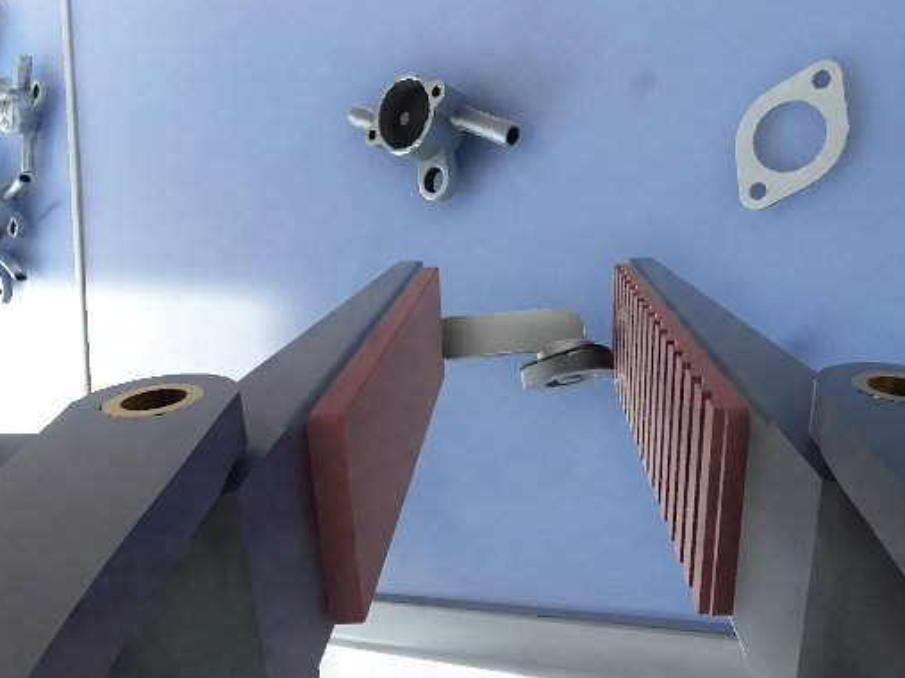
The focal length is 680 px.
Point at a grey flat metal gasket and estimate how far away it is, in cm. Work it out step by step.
Location: (804, 177)
Edge pixels: (765, 92), (819, 180)
Size in pixels = √((819 - 765)² + (180 - 92)²) = 103 px
Actual size ≈ 2.1 cm
Distance = focal length × actual size / size in pixels = 680 × 2.1 / 103 = 13.9 cm
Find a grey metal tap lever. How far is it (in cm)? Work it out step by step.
Location: (563, 348)
Edge pixels: (443, 357), (603, 345)
Size in pixels = √((603 - 443)² + (357 - 345)²) = 160 px
Actual size ≈ 2.9 cm
Distance = focal length × actual size / size in pixels = 680 × 2.9 / 160 = 12.3 cm
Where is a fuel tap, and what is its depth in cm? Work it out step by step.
Location: (2, 104)
Edge pixels: (1, 130), (49, 97)
Size in pixels = √((49 - 1)² + (130 - 97)²) = 58 px
Actual size ≈ 2.6 cm
Distance = focal length × actual size / size in pixels = 680 × 2.6 / 58 = 30.5 cm
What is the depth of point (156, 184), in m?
0.262
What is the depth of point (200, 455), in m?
0.039
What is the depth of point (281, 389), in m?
0.061
